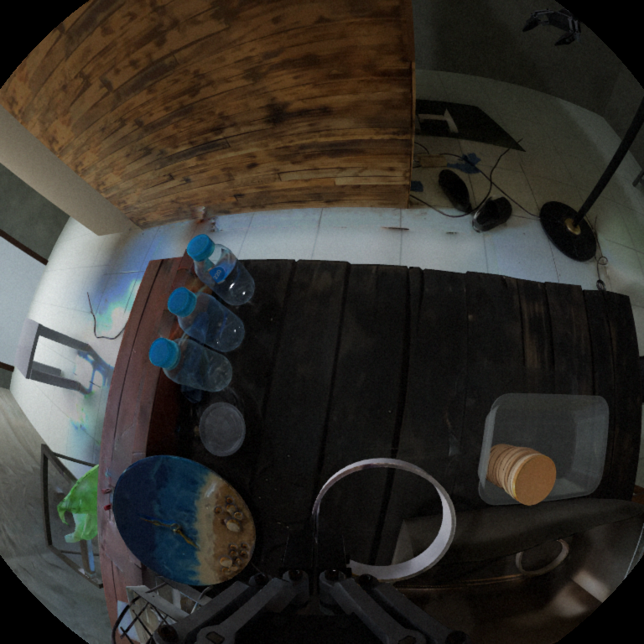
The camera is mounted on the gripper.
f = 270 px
Prompt: If I'm looking through this camera, how far away is the spot at x=543, y=525? [centimeters]
Response: Roughly 13.9 cm.

Prompt: depth check: the blue beach clock at pixel x=163, y=519 vs the standing fan at pixel x=566, y=240, which is farther
Response: The standing fan.

Prompt: how far past the stacked disc at pixel x=528, y=480 is the water bottle at pixel x=210, y=318, depth-wise
[centimeters]
Response: Roughly 13.1 cm.

Prompt: Estimate depth: the tape ring at pixel x=449, y=520. [centimeters]
Response: Roughly 11.5 cm.

Prompt: What is the distance between the camera and the spot at x=418, y=424? [centimeters]
Response: Roughly 28.7 cm.

Prompt: Please determine how far apart the standing fan at pixel x=566, y=240 and the water bottle at pixel x=210, y=318 are. [centimeters]
Response: Roughly 162.3 cm.

Prompt: please estimate depth for the spot at x=544, y=319
[centimeters]
Response: Roughly 28.7 cm.

Prompt: Estimate how far from the lens the spot at x=341, y=495 is. [centimeters]
Response: Roughly 27.7 cm.

